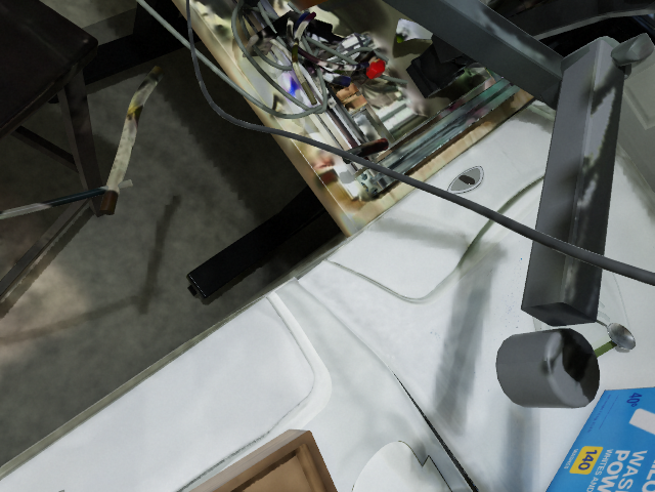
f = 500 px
how far away is the metal spoon located at 623,341 from the camera in this shot
[centimeters]
77.3
Judge whether the spot at pixel 578,392 lies more than 10 cm away from the camera.
yep
closer to camera: the spot at pixel 628,137 or the spot at pixel 292,219?
spot at pixel 292,219
Estimate the camera's range to the spot at pixel 110,436. [centimeters]
51.0
what is distance of the spot at pixel 203,253 to the camera
[centimeters]
151.2
Taking depth into account, what's the distance between the spot at pixel 628,137 and the metal spoon located at 623,341? [centimeters]
156.9
